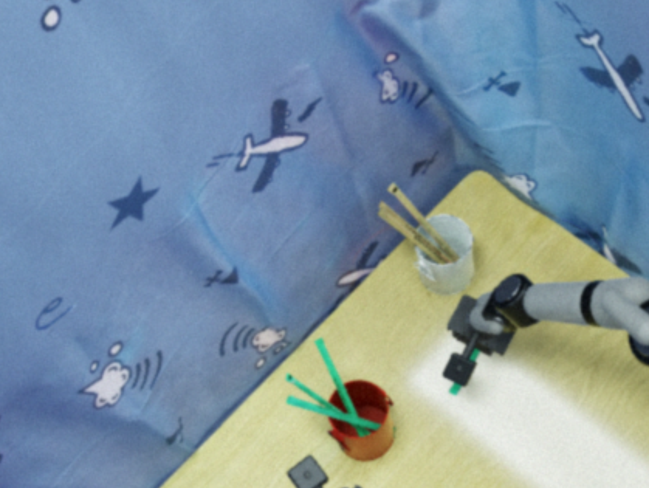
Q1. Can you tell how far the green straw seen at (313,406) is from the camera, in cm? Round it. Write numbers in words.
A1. One hundred seventy-nine centimetres.

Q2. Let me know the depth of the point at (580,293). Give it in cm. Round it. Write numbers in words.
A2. One hundred fifty-nine centimetres.

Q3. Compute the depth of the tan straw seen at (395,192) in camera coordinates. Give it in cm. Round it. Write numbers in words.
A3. One hundred ninety-one centimetres.

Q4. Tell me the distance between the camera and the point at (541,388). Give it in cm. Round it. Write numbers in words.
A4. One hundred ninety-two centimetres.

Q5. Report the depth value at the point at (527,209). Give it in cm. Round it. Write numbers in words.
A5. Two hundred eight centimetres.

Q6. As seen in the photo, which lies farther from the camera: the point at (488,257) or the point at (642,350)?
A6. The point at (488,257).

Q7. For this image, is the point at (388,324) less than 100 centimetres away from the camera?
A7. No.

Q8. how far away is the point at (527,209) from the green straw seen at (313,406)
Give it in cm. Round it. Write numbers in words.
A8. Fifty-six centimetres.

